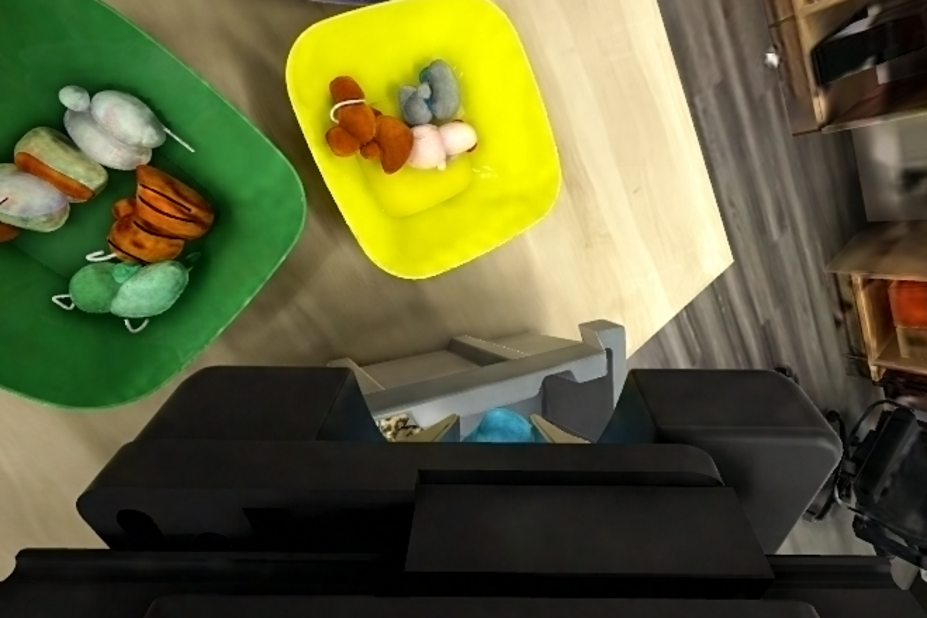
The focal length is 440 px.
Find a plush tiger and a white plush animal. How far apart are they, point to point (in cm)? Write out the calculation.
Plush tiger: at (172, 210), depth ~ 29.5 cm
White plush animal: at (113, 134), depth ~ 28.1 cm
Gap across the image ~ 5.4 cm
Depth gap = 29.5 - 28.1 = 1.4 cm
Straight-line distance = sqrt(gap across the image**2 + depth gap**2) = sqrt(5.4**2 + 1.4**2) = 5.6 cm
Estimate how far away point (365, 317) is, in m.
0.41
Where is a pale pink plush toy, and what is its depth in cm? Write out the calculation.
Location: (446, 147)
Edges: (440, 125), (440, 169)
Size in pixels = 169 - 125 = 44 px
Real size ~ 3.9 cm
Distance from the camera = focal length * real size / size in pixels = 440 * 3.9 / 44 = 39.0 cm
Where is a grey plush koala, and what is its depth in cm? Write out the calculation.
Location: (438, 73)
Edges: (403, 117), (455, 79)
Size in pixels = sqrt((455 - 403)**2 + (117 - 79)**2) = 64 px
Real size ~ 5.6 cm
Distance from the camera = focal length * real size / size in pixels = 440 * 5.6 / 64 = 38.5 cm
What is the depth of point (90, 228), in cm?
30.5
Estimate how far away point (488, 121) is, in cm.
42.0
